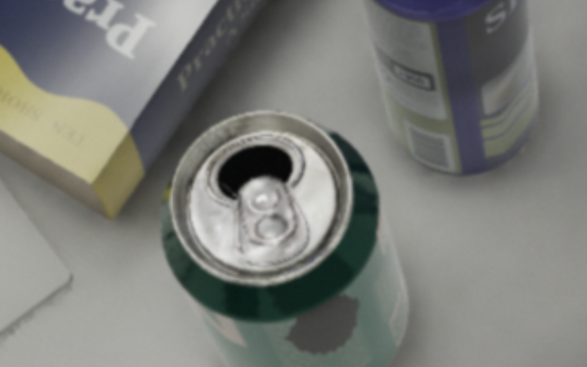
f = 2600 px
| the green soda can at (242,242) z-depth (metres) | 0.752 |
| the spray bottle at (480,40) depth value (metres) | 0.772 |
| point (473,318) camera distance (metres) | 0.859 |
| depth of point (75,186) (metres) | 0.869 |
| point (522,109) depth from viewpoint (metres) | 0.845 |
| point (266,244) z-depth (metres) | 0.748 |
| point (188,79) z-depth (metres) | 0.877 |
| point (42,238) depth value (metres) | 0.885 |
